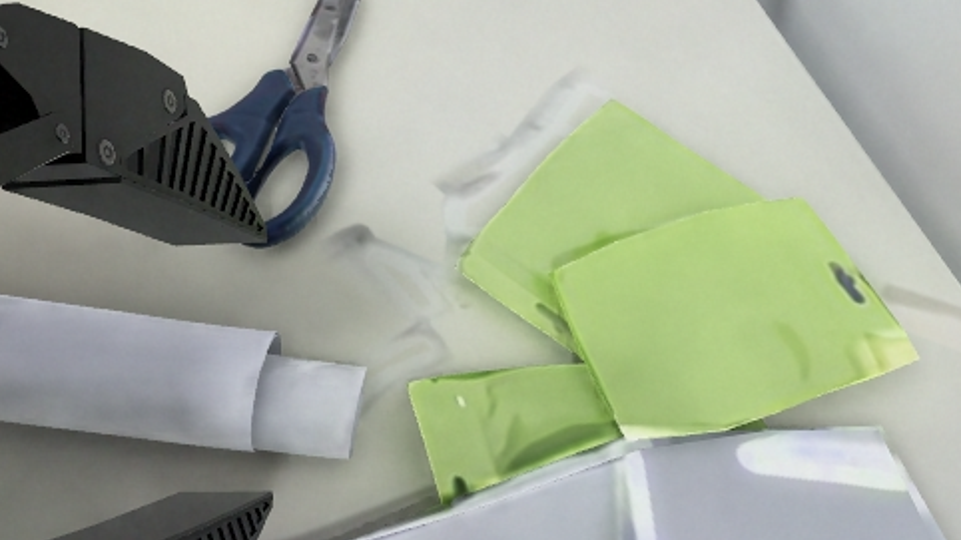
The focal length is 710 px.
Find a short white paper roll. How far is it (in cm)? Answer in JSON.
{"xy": [104, 349], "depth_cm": 25.9}
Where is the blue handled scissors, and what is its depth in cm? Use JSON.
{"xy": [312, 76], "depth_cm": 37.9}
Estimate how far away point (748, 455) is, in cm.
32.5
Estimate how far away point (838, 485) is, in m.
0.330
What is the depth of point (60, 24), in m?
0.118
